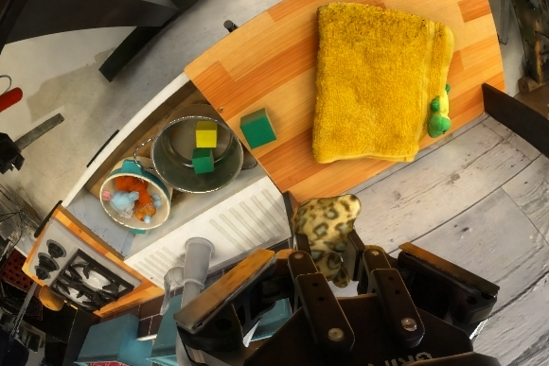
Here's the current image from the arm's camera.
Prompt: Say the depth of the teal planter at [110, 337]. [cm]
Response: 41.9 cm.

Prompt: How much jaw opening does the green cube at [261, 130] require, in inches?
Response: It measures about 1.2 in.

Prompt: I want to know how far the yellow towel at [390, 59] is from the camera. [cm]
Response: The depth is 20.5 cm.

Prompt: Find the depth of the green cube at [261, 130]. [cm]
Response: Somewhere near 24.5 cm.

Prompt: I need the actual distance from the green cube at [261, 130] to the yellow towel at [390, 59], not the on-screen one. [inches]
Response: Straight line: 6.2 in.

